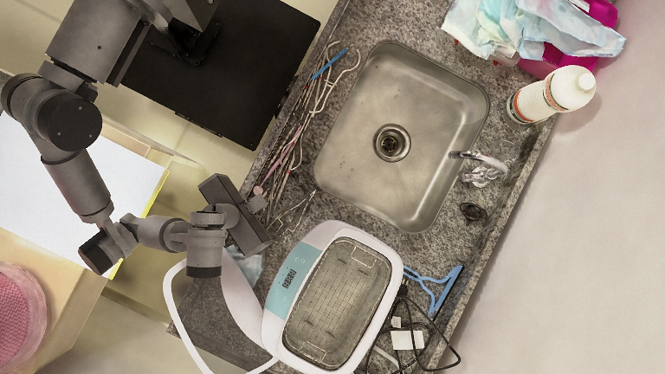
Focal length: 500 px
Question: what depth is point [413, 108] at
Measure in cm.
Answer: 125.8 centimetres

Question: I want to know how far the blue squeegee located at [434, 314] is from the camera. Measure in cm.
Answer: 111.5 centimetres

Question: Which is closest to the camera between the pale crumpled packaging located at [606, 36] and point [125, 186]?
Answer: the pale crumpled packaging located at [606, 36]

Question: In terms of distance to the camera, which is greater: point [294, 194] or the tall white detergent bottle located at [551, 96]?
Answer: point [294, 194]

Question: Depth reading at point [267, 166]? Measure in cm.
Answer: 110.2 centimetres

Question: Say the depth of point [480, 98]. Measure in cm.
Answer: 117.9 centimetres

